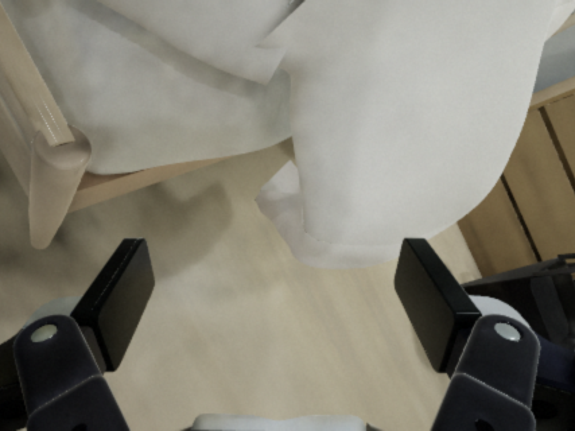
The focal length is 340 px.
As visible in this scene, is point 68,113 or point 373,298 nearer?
point 68,113

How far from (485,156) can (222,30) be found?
263mm

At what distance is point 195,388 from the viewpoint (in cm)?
84.0

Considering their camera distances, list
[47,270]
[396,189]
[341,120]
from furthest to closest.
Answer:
1. [47,270]
2. [396,189]
3. [341,120]

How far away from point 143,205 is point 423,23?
2.585 ft

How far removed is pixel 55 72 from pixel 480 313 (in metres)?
0.414

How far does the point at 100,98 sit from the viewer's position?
0.986ft

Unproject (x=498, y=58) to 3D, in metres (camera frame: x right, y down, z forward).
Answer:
(0.166, -0.123, 0.274)

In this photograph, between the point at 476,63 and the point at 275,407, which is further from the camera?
the point at 275,407

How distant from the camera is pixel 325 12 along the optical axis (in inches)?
7.95

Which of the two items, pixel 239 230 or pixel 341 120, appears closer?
pixel 341 120

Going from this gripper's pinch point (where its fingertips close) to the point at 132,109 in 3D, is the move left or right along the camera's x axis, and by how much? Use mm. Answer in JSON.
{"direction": "left", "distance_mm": 147}

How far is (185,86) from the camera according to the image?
30.4 centimetres

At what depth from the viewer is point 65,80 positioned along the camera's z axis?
32.4cm

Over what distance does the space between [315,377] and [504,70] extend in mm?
1027

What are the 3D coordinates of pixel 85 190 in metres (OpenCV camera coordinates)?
(-0.276, -0.034, 0.441)

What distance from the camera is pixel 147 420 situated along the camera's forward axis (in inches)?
29.75

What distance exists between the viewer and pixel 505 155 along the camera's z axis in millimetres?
344

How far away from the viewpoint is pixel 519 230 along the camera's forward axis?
5.695 ft

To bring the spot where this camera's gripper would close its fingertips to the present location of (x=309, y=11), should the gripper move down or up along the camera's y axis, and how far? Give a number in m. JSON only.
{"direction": "up", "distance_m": 0.127}

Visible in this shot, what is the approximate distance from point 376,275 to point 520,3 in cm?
121.3

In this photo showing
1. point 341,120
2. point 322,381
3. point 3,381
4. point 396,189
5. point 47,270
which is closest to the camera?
point 3,381

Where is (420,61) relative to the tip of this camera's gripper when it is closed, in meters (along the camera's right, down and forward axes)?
(0.103, -0.123, 0.123)

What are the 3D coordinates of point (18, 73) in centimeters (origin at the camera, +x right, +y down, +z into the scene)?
(-24.0, -12.6, 28.5)

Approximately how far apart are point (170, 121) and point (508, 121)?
1.073 ft

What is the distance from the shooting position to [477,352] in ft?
0.229

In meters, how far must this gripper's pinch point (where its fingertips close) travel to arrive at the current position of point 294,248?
0.241
